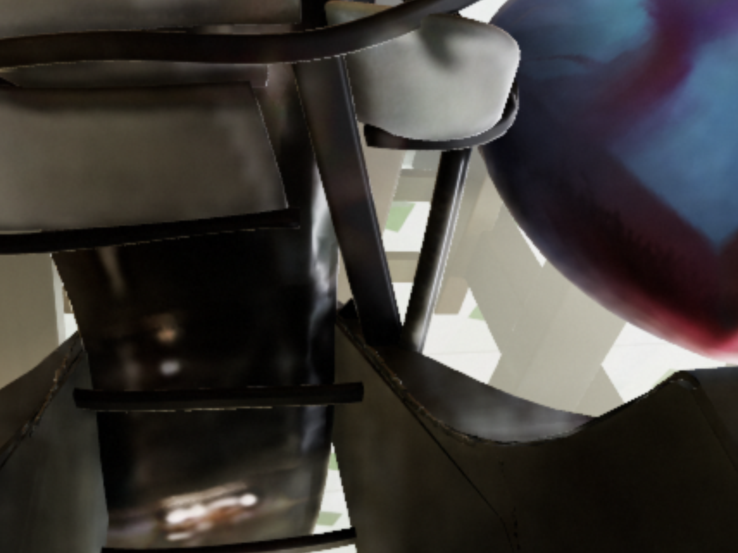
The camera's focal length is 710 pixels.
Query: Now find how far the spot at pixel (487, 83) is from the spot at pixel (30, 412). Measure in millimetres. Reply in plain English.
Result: Straight-line distance, the spot at pixel (30, 412) to the spot at pixel (487, 83): 68 millimeters.
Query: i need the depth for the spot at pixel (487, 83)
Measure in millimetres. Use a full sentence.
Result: The estimated depth of the spot at pixel (487, 83) from the camera is 81 millimeters.
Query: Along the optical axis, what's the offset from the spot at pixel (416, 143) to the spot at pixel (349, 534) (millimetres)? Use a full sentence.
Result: How much farther the spot at pixel (349, 534) is than the spot at pixel (416, 143) from the camera: 38 millimeters.
